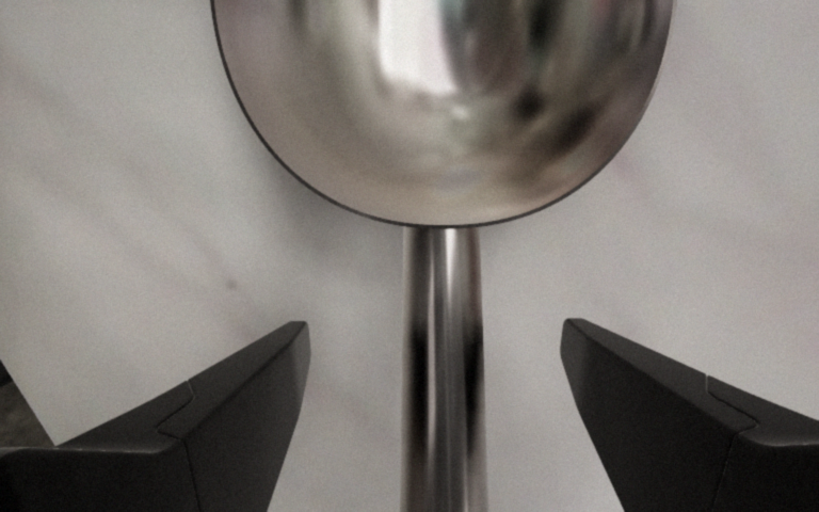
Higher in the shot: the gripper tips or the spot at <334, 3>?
In the shot, the spot at <334, 3> appears higher than the gripper tips.

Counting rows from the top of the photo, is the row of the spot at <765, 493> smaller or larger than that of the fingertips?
The row number is larger for the spot at <765, 493>.

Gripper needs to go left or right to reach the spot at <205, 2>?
The spot at <205, 2>? left.

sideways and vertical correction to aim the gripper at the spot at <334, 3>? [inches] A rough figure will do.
Translate 1 in to the left and 3 in up.

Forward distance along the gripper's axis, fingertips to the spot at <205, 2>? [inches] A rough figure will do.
That'd be 2 in.

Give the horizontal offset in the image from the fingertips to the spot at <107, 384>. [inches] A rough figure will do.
It comes to 4 in to the left.

